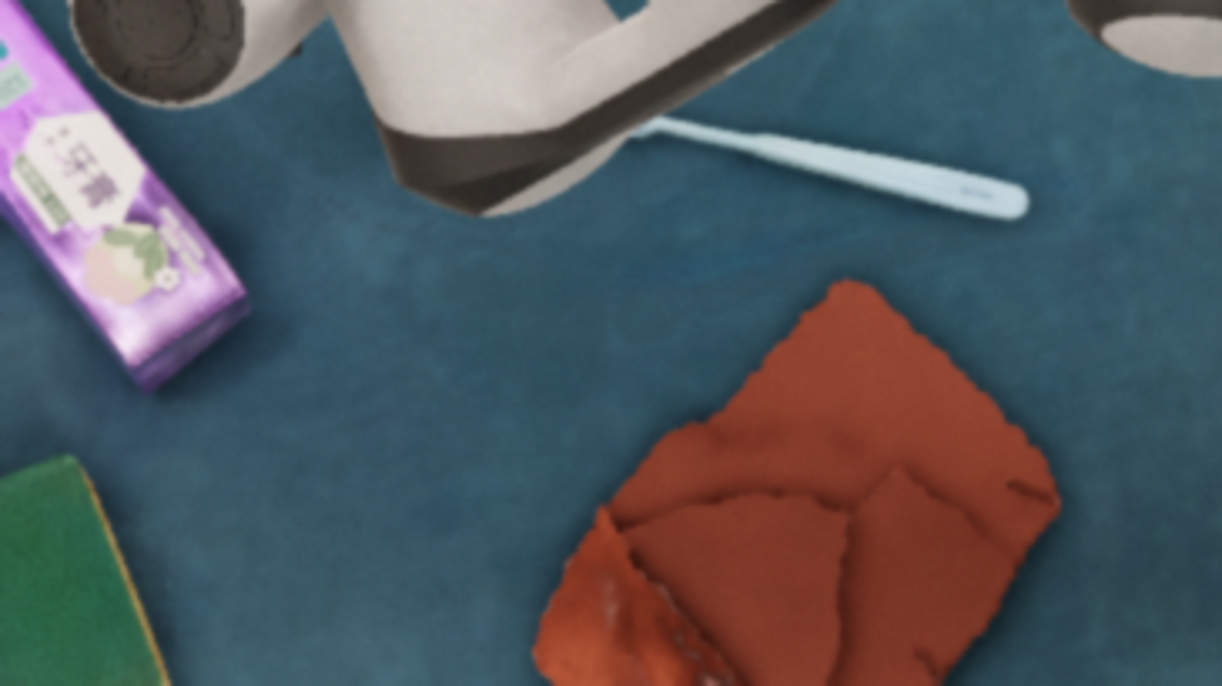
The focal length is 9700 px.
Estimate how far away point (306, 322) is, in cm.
401.6
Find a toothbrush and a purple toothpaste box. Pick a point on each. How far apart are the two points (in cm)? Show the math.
Toothbrush: pixel (972, 202), depth ~ 402.9 cm
Purple toothpaste box: pixel (128, 235), depth ~ 398.6 cm
Difference across the image ~ 34.4 cm
Depth difference = 402.9 - 398.6 = 4.3 cm
Straight-line distance = sqrt(difference across the image**2 + depth difference**2) = sqrt(34.4**2 + 4.3**2) = 34.7 cm
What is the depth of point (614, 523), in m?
3.981
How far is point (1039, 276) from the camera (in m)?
4.026
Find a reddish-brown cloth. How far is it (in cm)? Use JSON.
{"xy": [915, 547], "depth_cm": 396.8}
